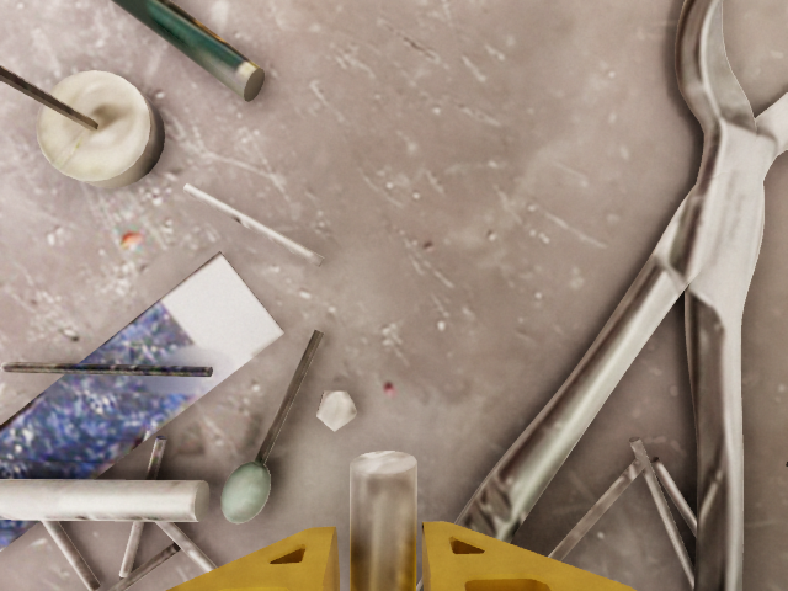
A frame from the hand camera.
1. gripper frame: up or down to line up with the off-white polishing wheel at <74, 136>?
Up
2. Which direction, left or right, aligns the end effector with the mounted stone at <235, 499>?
Left
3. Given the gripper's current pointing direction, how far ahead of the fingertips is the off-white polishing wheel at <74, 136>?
Approx. 4.1 centimeters
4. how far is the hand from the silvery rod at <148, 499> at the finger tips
Approx. 5.0 centimeters
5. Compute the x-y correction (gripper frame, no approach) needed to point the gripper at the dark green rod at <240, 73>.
Left 2.8 centimeters; up 7.9 centimeters
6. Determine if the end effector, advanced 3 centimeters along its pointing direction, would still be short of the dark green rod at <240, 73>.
Yes
